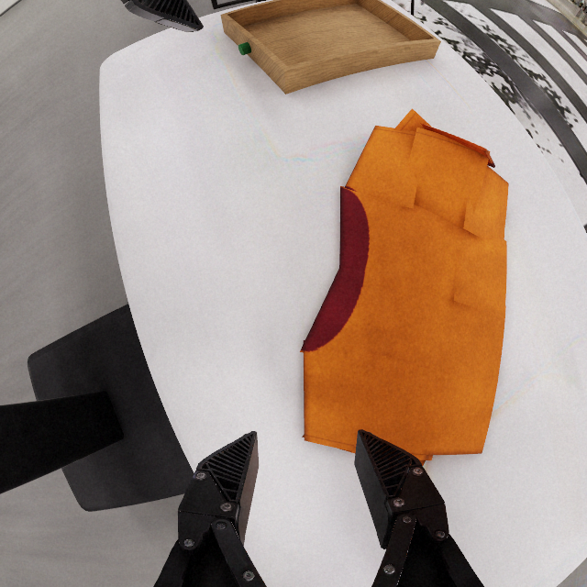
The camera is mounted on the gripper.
Question: What distance separates the shirt @ (371, 366) from the camera (cm)? Digits only.
Answer: 24.4

Question: Judging by depth only, is the spot at pixel (249, 201) nearer to the viewer than the box @ (293, 49)? Write 1 for yes and 0 for no.
Answer: 1

Question: What's the distance between the spot at pixel (197, 415) and the box @ (293, 49) (cm)? Digits only.
Answer: 48.3

Question: i need the depth for the spot at pixel (49, 248)
[cm] Digits only.
Answer: 108.1

Question: Distance, the spot at pixel (177, 432) to the shirt @ (371, 366) (cm)? Digits only.
Answer: 18.8

Question: what depth is the spot at pixel (197, 415) at
[cm] Digits only.
Answer: 25.1

Question: camera to the spot at pixel (444, 270) distance pls
[cm] Digits only.
Answer: 25.7

Question: How far from the camera would you say the spot at pixel (177, 432) is (cm)? Digits only.
Answer: 24.7

